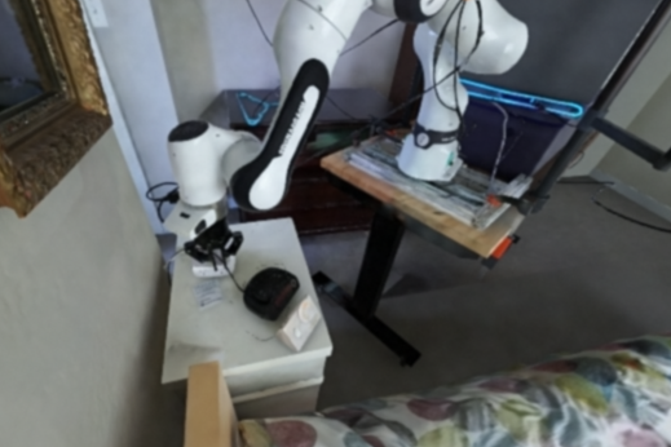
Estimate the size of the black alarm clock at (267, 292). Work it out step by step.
True span ≈ 13.4 cm
Endpoints: (253, 313), (284, 270)
Span in the image = sqrt((284 - 253)^2 + (313 - 270)^2) = 53 px
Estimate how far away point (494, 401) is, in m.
0.82
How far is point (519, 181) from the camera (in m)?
0.92
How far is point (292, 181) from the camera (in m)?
1.53
